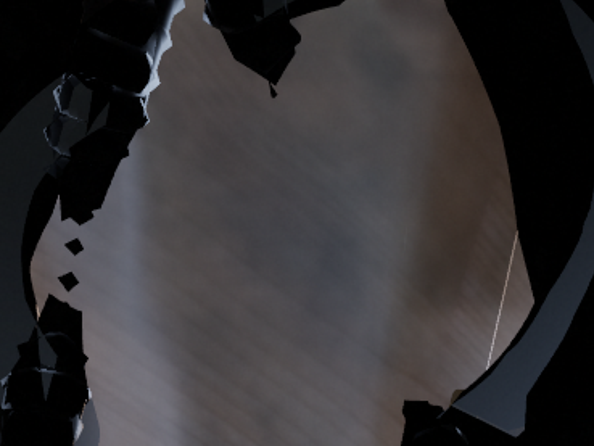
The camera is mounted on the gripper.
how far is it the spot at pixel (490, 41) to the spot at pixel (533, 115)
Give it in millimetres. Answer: roughly 3 mm
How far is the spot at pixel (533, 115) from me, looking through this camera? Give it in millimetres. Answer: Looks like 17 mm.
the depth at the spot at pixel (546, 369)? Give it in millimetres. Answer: Estimated at 15 mm.
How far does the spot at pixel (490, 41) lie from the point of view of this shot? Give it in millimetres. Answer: It's about 16 mm away.
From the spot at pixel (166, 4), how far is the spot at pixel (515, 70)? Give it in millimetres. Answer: About 12 mm apart.
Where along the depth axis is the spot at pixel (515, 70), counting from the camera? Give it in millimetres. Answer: 17 mm.
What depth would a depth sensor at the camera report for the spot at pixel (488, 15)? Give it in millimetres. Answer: The depth is 16 mm.
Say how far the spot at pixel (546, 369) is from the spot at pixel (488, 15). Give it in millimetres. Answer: 12 mm
